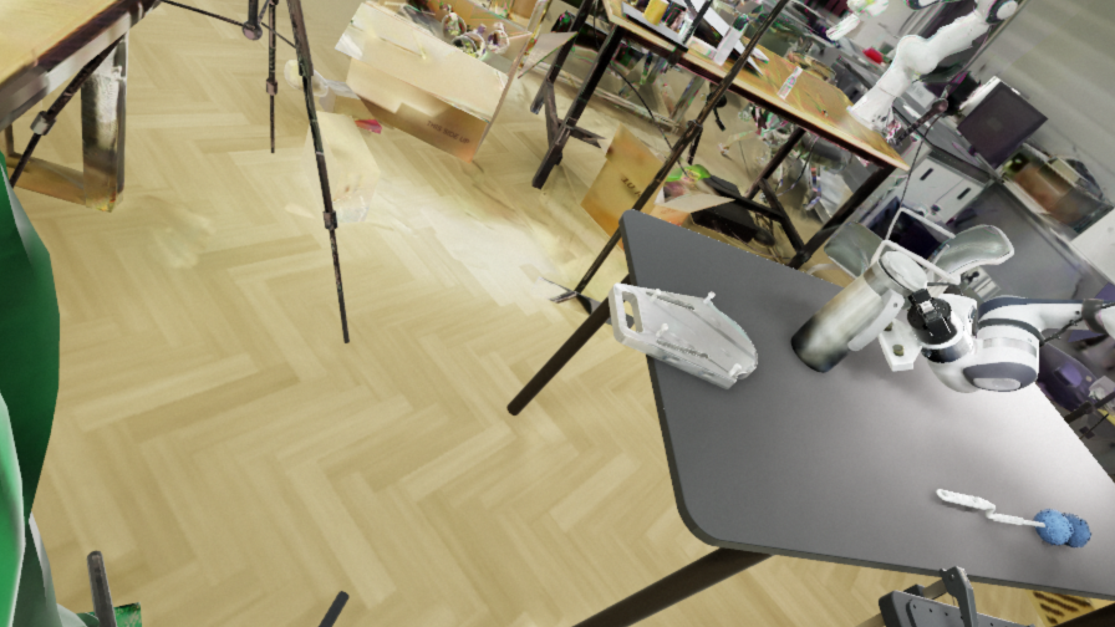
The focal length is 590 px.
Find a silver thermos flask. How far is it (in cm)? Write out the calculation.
Position in the image: (855, 317)
Edge pixels: (833, 298), (871, 341)
Size in pixels = √((871 - 833)² + (341 - 298)²) = 57 px
Real size ≈ 10.4 cm
Distance from the camera = focal length × real size / size in pixels = 590 × 10.4 / 57 = 107.6 cm
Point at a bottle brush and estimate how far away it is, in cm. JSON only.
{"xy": [1078, 529], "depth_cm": 106.0}
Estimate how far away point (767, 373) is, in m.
1.043
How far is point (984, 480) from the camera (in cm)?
113.3
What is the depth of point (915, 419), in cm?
117.2
